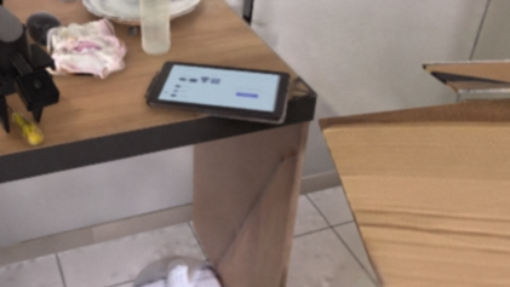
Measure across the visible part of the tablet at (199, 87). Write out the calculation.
Actual size ≈ 21.6 cm
Edge pixels: (150, 82), (287, 98)
Apparent size = √((287 − 150)² + (98 − 82)²) = 138 px
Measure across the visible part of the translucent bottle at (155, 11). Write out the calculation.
Actual size ≈ 4.8 cm
Edge pixels: (140, 12), (169, 11)
Apparent size = √((169 − 140)² + (12 − 11)²) = 29 px
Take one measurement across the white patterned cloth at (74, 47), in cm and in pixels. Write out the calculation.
Actual size ≈ 13.1 cm
Edge pixels: (47, 46), (125, 49)
Apparent size = √((125 − 47)² + (49 − 46)²) = 78 px
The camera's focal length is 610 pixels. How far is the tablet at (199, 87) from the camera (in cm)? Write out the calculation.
Distance = focal length × actual size ÷ apparent size = 610 × 21.6 ÷ 138 = 95.5 cm
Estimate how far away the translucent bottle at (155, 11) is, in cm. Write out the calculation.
Distance = focal length × actual size ÷ apparent size = 610 × 4.8 ÷ 29 = 101.0 cm
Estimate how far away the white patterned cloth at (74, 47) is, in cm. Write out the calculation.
Distance = focal length × actual size ÷ apparent size = 610 × 13.1 ÷ 78 = 102.4 cm
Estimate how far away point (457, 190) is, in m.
0.46
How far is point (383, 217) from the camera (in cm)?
44.0
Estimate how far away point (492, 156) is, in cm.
49.3
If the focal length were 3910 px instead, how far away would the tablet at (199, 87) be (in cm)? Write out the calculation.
Distance = focal length × actual size ÷ apparent size = 3910 × 21.6 ÷ 138 = 612.0 cm
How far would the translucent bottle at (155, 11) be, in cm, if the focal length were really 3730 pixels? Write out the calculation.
Distance = focal length × actual size ÷ apparent size = 3730 × 4.8 ÷ 29 = 617.4 cm
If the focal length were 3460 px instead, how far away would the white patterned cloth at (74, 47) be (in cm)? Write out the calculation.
Distance = focal length × actual size ÷ apparent size = 3460 × 13.1 ÷ 78 = 581.1 cm
